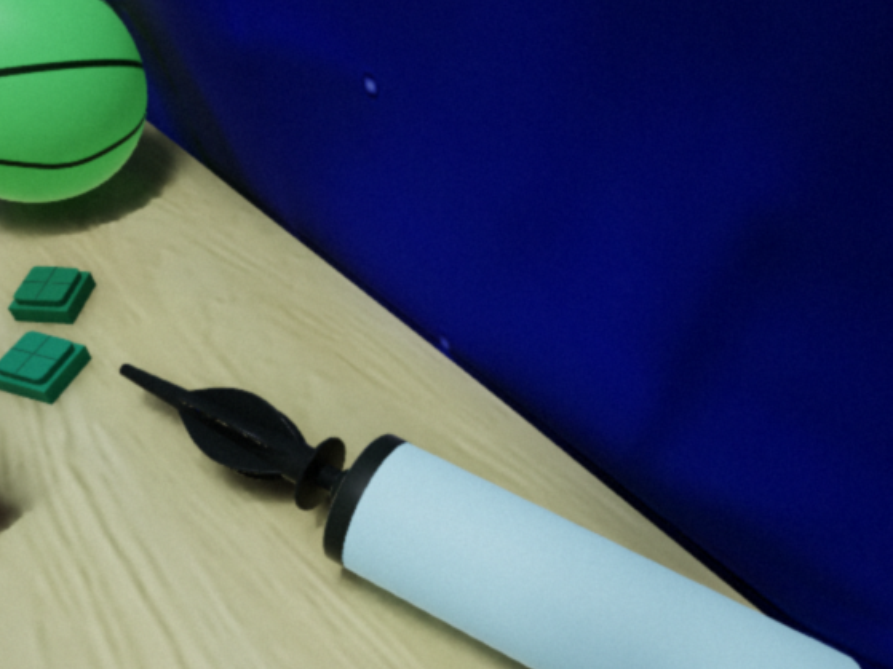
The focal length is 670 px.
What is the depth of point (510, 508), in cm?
22.6
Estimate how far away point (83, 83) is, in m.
0.353
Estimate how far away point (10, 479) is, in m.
0.292
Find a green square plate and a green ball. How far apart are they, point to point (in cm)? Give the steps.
Green square plate: pixel (45, 364), depth ≈ 31.6 cm
Green ball: pixel (35, 107), depth ≈ 34.2 cm
Difference in the image plane ≈ 13.3 cm
Depth difference = 34.2 − 31.6 = 2.6 cm
Distance = √(difference in the image plane² + depth difference²) = √(13.3² + 2.6²) = 13.6 cm
